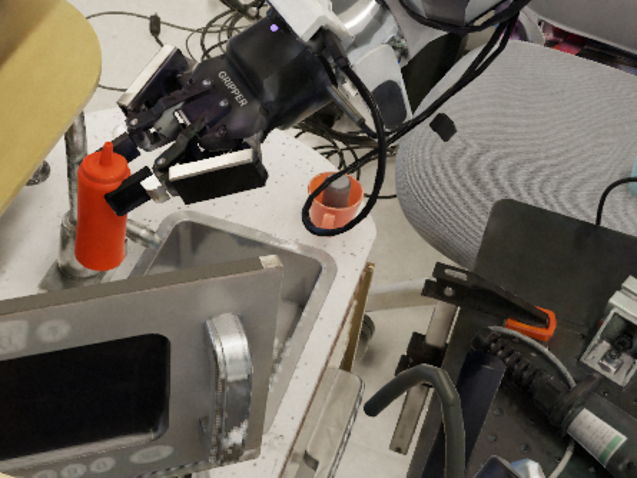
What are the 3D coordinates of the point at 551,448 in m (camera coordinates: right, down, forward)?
(0.170, 0.153, 0.836)

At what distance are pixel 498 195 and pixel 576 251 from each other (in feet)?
1.319

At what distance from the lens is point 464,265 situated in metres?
1.382

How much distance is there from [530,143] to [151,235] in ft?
1.868

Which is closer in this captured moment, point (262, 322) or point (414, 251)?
point (262, 322)

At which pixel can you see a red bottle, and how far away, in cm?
(98, 168), 77.4 cm

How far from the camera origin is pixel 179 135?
77.6cm

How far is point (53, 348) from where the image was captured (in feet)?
1.892

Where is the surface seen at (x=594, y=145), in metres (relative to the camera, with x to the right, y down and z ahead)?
(0.358, -0.121, 1.482)

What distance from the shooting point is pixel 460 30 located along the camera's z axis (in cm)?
74.7

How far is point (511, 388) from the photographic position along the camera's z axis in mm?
872

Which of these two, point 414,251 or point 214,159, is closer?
point 214,159

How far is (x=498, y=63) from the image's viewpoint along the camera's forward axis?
158.8 centimetres

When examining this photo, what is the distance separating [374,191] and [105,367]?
0.191m

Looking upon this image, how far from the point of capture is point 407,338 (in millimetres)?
1843

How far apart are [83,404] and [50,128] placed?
0.322 m

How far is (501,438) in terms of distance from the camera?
0.837 m
